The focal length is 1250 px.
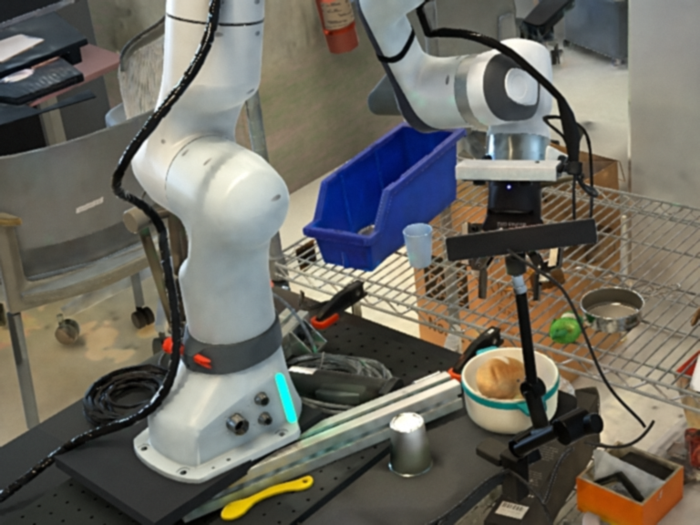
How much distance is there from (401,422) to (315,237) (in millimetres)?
635

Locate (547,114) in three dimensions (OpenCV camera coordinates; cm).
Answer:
(26.9, -20.2, 170.0)

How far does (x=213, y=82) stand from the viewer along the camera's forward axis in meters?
1.376

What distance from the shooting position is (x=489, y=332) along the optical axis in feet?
5.806

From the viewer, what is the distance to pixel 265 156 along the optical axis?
6.949ft

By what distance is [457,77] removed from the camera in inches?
64.04

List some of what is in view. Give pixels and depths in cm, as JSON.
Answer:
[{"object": "silver pot", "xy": [597, 310], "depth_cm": 194.6}, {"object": "yellow utensil", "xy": [233, 513], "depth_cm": 151.7}, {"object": "light blue cup", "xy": [418, 259], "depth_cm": 212.0}, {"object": "blue plastic bin", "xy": [421, 168], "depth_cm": 218.6}]

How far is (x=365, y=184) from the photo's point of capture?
2.275m

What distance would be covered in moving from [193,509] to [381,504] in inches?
9.03

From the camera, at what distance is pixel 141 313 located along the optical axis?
347.6 centimetres

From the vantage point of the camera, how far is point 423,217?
2253mm

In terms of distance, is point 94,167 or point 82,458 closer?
point 82,458

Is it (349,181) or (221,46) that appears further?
(349,181)

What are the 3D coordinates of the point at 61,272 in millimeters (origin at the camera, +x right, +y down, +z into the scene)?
(-638, 21, 2761)

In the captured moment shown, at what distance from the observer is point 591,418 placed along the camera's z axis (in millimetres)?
1468

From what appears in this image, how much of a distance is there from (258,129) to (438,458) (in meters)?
0.732

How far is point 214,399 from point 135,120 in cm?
129.5

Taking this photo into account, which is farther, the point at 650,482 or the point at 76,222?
the point at 76,222
